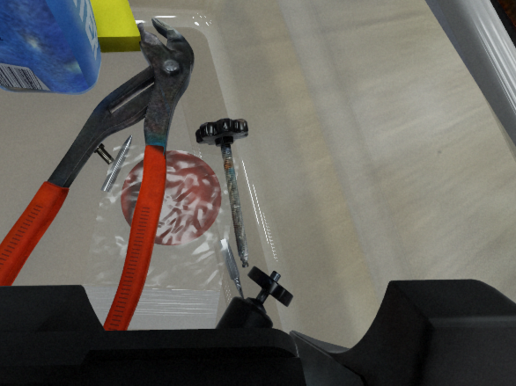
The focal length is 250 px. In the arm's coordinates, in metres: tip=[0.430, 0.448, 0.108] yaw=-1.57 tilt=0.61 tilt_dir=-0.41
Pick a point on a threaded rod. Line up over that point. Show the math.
Threaded rod: pixel (211, 134)
Where the gripper would land: (236, 328)
Gap right in the picture ≈ -0.023 m
Gap up in the picture ≈ 0.118 m
Picture right, in the arm's axes = (cos(yaw), sin(yaw)) = (cos(-1.57), sin(-1.57)) = (0.001, -1.000)
Picture up, in the arm's axes = (-sin(yaw), cos(yaw)) = (1.000, 0.001)
Move = gap right × picture right + gap up × picture up = -0.023 × (0.001, -1.000) + 0.118 × (1.000, 0.001) = (0.118, 0.023) m
Goal = tip + move = (0.430, 0.448) + (0.118, 0.023) = (0.548, 0.471) m
Distance to move = √(0.118² + 0.023²) = 0.120 m
Lined up already (within 0.02 m)? 0.120 ≥ 0.02, so no
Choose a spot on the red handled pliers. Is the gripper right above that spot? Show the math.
Red handled pliers: pixel (166, 61)
Where the gripper would land: (236, 328)
Gap right in the picture ≈ -0.055 m
Gap up in the picture ≈ 0.177 m
Picture right, in the arm's axes = (cos(yaw), sin(yaw)) = (cos(-1.57), sin(-1.57)) = (0.001, -1.000)
Picture up, in the arm's axes = (-sin(yaw), cos(yaw)) = (1.000, 0.001)
Move = gap right × picture right + gap up × picture up = -0.055 × (0.001, -1.000) + 0.177 × (1.000, 0.001) = (0.177, 0.055) m
Goal = tip + move = (0.430, 0.448) + (0.177, 0.055) = (0.607, 0.503) m
Distance to move = √(0.177² + 0.055²) = 0.185 m
Lined up (within 0.02 m)? 0.185 ≥ 0.02, so no
